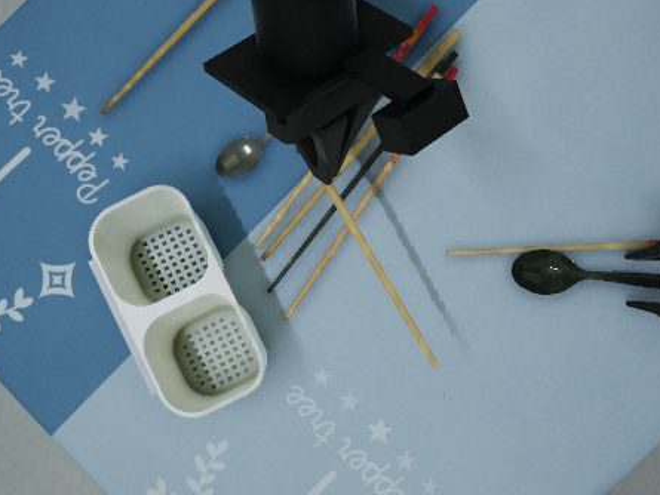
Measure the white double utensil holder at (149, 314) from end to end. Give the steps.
True size ~ 15.7 cm
Endpoints: (124, 200), (224, 406)
Size in pixels = sqrt((224 - 124)**2 + (406 - 200)**2) = 229 px
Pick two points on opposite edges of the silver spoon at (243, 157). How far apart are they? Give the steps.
True size ~ 2.9 cm
Endpoints: (239, 138), (248, 173)
Size in pixels = sqrt((248 - 239)**2 + (173 - 138)**2) = 36 px
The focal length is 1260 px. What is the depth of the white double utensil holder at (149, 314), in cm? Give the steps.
Distance = focal length * true size / size in pixels = 1260 * 15.7 / 229 = 86.4 cm
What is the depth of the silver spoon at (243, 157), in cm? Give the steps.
Distance = focal length * true size / size in pixels = 1260 * 2.9 / 36 = 101.5 cm
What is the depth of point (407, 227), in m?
0.966
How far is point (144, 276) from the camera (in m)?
0.962
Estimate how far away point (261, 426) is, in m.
0.950
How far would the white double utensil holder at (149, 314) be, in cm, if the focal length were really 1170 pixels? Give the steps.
Distance = focal length * true size / size in pixels = 1170 * 15.7 / 229 = 80.2 cm
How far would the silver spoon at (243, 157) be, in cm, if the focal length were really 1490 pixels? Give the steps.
Distance = focal length * true size / size in pixels = 1490 * 2.9 / 36 = 120.0 cm
